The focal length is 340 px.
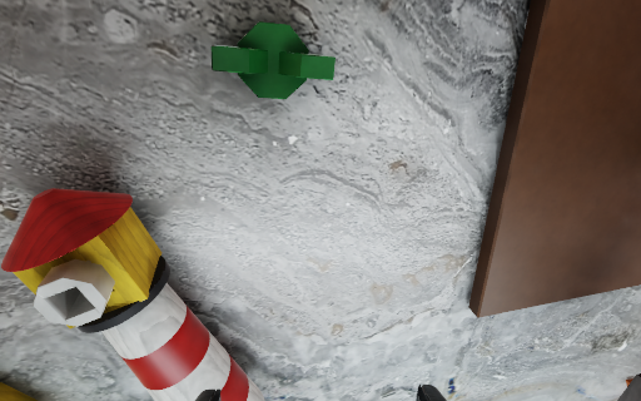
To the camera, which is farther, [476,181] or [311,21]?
[476,181]

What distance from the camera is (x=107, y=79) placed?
0.121 m

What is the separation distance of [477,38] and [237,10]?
9.8 centimetres

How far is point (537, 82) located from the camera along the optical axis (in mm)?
144

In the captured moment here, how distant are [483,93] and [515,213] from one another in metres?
0.063

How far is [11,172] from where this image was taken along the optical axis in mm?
127

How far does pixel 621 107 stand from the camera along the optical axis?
0.159m

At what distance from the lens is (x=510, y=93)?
157 mm

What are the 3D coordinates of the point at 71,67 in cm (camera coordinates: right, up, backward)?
(-8.5, 4.6, -11.7)

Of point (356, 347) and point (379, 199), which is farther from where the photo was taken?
point (356, 347)

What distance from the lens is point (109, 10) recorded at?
113 mm

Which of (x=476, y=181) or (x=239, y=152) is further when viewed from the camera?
(x=476, y=181)

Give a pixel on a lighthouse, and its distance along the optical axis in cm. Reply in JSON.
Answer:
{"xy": [102, 283], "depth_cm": 10.6}

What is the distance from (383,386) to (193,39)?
227 millimetres

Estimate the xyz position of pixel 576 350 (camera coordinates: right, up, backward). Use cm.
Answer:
(19.5, -11.4, -25.9)

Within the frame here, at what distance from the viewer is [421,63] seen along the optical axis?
0.142m

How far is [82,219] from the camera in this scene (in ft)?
0.345

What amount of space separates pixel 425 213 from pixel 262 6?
11.9 centimetres

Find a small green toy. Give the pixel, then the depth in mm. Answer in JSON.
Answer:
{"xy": [282, 63], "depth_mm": 112}
